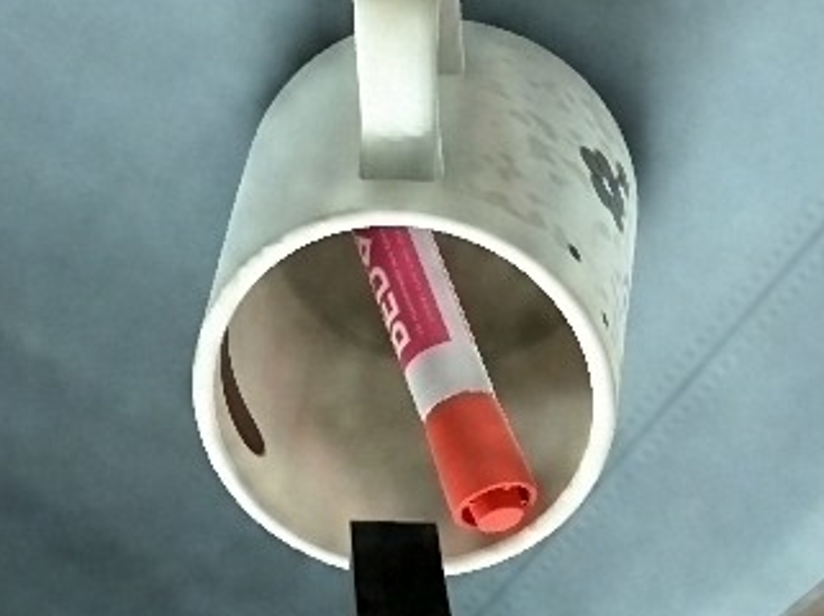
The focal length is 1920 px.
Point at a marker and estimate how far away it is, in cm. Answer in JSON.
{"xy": [422, 306], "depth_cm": 42.0}
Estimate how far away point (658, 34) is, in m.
0.453
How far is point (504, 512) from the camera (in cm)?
39.4
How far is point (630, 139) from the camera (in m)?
0.467
